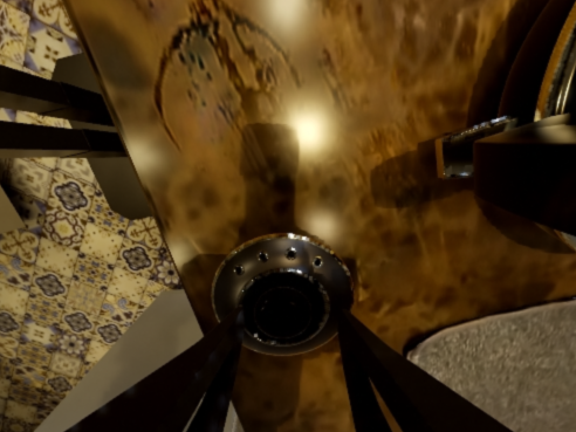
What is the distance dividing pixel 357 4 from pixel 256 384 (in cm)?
23.3

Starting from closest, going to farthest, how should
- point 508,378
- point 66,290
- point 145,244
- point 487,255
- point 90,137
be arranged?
point 487,255
point 508,378
point 90,137
point 145,244
point 66,290

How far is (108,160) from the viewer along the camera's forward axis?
2.734 feet

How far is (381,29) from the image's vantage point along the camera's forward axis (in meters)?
0.090

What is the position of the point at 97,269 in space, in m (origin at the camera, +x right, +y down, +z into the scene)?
(-1.117, 0.316, 1.247)

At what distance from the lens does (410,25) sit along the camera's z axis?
9.0cm

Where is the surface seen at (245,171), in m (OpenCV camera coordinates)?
(-0.022, -0.024, 0.109)

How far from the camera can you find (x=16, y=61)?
0.944 m

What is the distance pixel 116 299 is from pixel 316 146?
66.94 inches

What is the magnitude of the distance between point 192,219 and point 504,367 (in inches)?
9.35

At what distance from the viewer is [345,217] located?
0.380 feet

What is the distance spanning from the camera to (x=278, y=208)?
0.376ft

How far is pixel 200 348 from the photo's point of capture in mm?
64

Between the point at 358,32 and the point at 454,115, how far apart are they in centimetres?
6.2

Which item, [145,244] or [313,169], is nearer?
[313,169]

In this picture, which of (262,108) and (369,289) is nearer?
(262,108)

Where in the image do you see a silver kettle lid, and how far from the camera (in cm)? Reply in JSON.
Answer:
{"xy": [306, 273], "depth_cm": 10.2}

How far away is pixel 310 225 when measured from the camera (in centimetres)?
11.7
